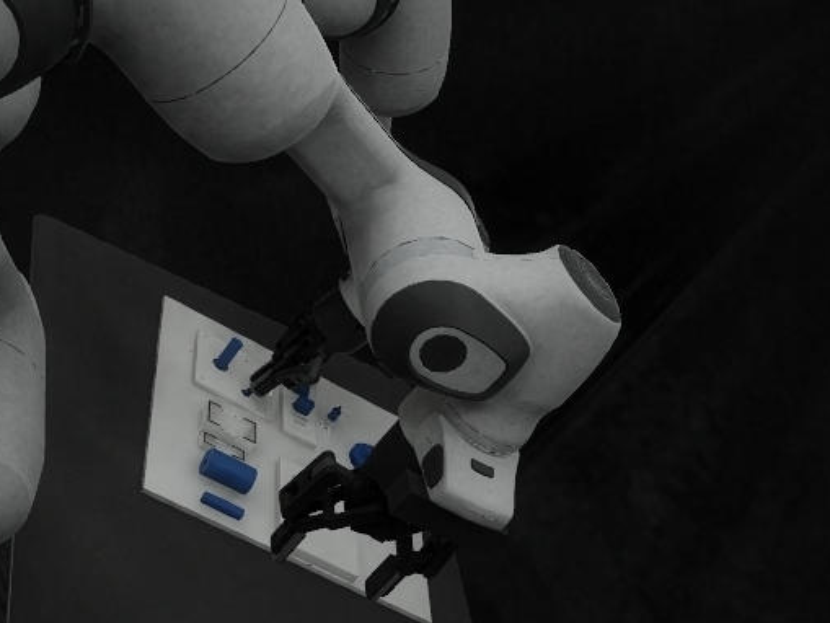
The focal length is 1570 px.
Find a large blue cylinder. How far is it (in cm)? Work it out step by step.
Pixel: (211, 468)
Opposite edges: (202, 458), (253, 484)
Apparent span = √((253 - 202)² + (484 - 458)²) = 57 px
Physical span ≈ 6.4 cm
Depth = focal length × physical span / apparent span = 1570 × 6.4 / 57 = 176.3 cm
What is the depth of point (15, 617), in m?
1.45
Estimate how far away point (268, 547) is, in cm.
174.9
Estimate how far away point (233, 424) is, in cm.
186.6
